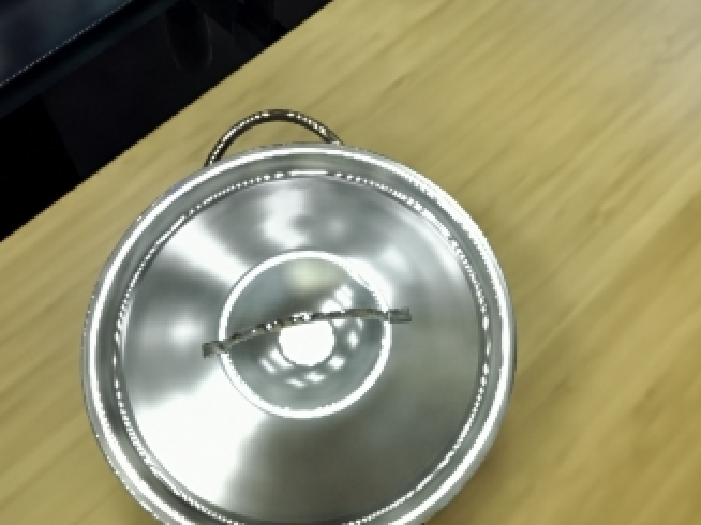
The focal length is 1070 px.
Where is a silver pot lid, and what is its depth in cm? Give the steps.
Pixel: (217, 337)
Edges: (81, 353), (516, 353)
Size in pixels = 516 - 81 = 435 px
True size ~ 12.0 cm
Distance from the camera = focal length * true size / size in pixels = 1070 * 12.0 / 435 = 29.5 cm
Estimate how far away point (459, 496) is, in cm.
34.6
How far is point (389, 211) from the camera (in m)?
0.327
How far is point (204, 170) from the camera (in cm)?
32.0
